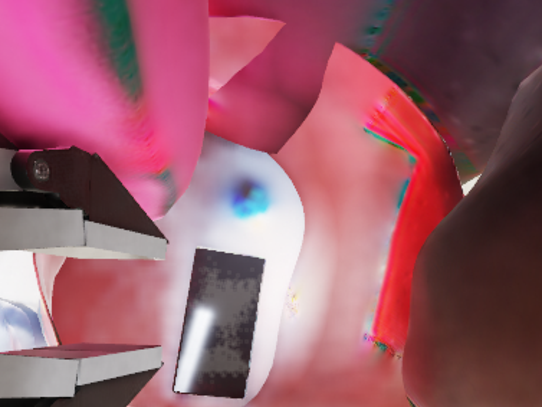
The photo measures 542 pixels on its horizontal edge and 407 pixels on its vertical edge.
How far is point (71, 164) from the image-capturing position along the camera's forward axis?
0.132m

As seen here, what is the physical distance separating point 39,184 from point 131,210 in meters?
0.033

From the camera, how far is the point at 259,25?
33.5 centimetres

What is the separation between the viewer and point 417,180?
39.5cm

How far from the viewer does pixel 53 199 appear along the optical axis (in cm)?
12.9

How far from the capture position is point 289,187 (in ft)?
1.825

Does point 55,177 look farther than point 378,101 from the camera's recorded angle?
No

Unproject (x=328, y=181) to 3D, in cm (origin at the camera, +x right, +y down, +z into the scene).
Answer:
(5.4, -1.9, 49.8)

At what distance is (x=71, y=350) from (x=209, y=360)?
1.211 ft

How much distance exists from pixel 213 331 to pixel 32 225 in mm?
408

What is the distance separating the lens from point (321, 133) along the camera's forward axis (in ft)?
1.523

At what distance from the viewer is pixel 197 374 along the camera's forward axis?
499 mm

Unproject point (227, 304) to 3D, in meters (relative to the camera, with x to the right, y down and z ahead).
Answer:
(-0.039, 0.096, 0.518)

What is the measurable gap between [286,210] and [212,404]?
201 mm

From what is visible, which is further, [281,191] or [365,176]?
[281,191]

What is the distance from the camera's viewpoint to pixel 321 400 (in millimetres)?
417

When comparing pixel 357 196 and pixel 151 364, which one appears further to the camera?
pixel 357 196
